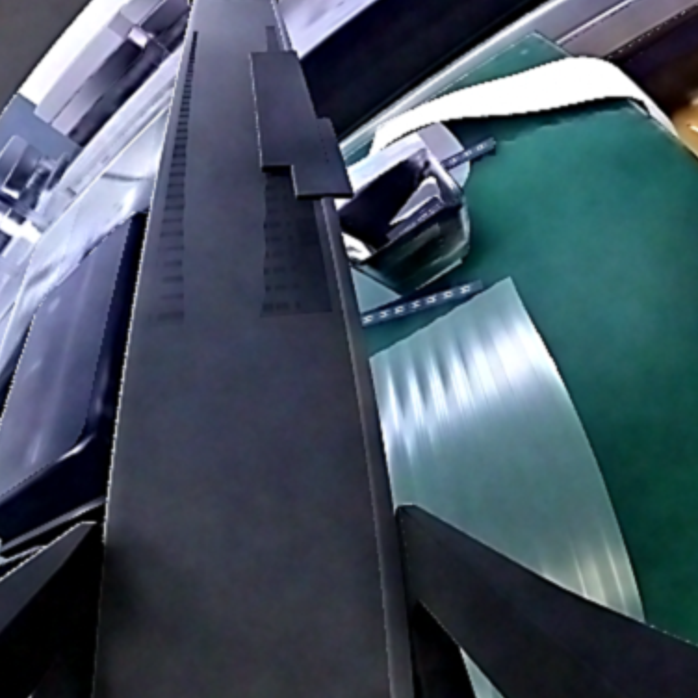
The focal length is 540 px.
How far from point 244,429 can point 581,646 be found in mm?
62

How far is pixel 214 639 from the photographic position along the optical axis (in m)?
0.063

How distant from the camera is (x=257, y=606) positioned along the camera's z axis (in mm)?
67

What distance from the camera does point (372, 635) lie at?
6.6 cm

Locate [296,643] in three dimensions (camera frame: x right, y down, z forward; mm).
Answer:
(-6, 39, 64)

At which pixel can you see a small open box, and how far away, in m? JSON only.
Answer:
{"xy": [374, 216], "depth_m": 0.615}

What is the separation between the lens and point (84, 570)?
59 mm

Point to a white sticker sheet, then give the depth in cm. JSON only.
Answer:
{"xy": [607, 78], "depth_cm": 52.7}

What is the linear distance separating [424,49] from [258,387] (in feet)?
2.555

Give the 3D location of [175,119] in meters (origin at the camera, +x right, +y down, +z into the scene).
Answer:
(-0.051, -0.073, 0.153)

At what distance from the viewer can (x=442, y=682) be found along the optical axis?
0.199 ft

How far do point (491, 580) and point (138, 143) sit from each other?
1.279 m

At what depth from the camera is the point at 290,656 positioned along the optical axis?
0.063 metres

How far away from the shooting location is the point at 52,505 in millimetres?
532

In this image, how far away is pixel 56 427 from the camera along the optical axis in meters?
0.530

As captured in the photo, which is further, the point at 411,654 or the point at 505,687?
the point at 411,654

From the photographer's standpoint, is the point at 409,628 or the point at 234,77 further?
the point at 234,77

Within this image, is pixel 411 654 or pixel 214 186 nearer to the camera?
pixel 411 654
